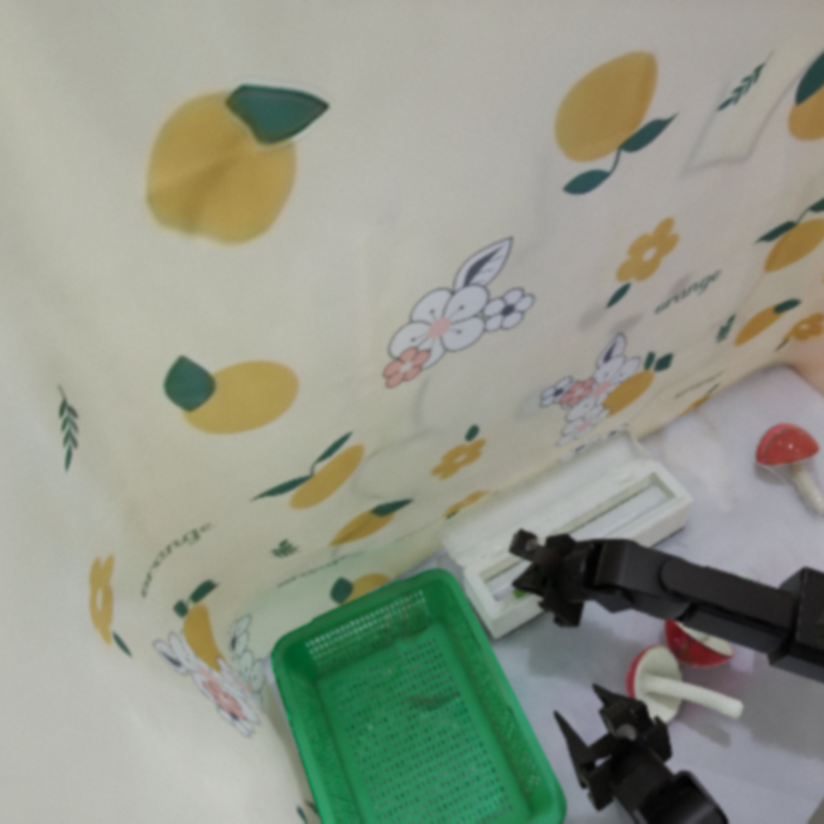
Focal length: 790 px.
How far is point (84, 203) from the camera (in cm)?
41.3
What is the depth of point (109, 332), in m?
0.484
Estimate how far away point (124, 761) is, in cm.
46.1
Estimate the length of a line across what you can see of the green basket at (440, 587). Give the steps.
Actual size ≈ 26.4 cm
Opposite edges: (307, 779), (511, 687)
Size in the image = sqrt((511 - 307)^2 + (779 - 687)^2) = 224 px
